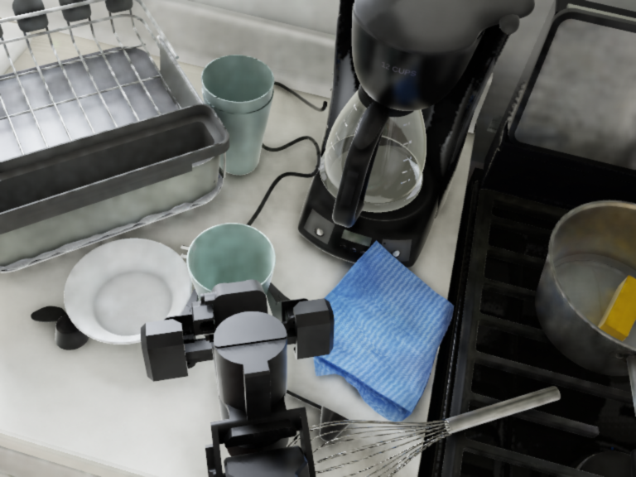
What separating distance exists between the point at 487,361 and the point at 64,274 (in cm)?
49.9

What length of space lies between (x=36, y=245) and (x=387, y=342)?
41.0cm

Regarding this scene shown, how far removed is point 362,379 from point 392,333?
0.079 meters

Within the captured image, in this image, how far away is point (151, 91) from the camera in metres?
0.910

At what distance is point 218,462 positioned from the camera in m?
0.486

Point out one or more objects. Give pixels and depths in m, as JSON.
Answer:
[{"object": "dish rack", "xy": [71, 164], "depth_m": 0.711}, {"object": "blue cloth", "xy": [387, 339], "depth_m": 0.742}, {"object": "grate", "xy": [479, 247], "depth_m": 0.791}, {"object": "glass coffee carafe", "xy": [366, 153], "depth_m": 0.671}]

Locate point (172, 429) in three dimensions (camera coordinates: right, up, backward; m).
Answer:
(-0.150, -0.198, -0.659)

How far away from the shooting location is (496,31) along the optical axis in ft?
2.188

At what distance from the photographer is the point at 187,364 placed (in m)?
0.633

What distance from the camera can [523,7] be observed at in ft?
2.075

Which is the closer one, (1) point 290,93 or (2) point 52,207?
(2) point 52,207

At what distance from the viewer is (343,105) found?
2.651 ft

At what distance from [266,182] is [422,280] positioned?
0.250 metres

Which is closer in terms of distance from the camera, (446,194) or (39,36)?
(446,194)

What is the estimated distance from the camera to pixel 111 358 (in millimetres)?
699

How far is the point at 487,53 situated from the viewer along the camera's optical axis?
0.680 metres

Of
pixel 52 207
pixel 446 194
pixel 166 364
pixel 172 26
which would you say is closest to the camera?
pixel 166 364

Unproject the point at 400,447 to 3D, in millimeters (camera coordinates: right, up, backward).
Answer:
(87, -220, -670)
